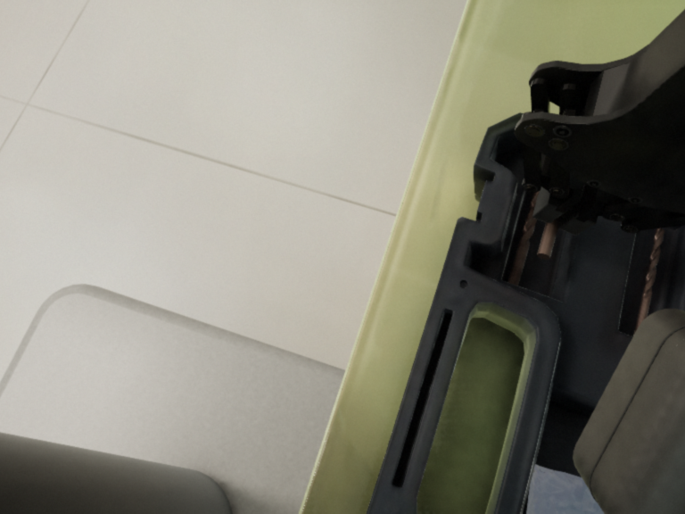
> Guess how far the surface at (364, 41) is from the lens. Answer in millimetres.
1303 mm
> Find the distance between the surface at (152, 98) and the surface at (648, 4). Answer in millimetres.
1043 mm
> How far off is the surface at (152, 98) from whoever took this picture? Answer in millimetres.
1253 mm
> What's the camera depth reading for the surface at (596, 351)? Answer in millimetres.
281 mm
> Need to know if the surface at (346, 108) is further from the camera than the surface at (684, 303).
yes
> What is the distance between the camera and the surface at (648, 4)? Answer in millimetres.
391 mm
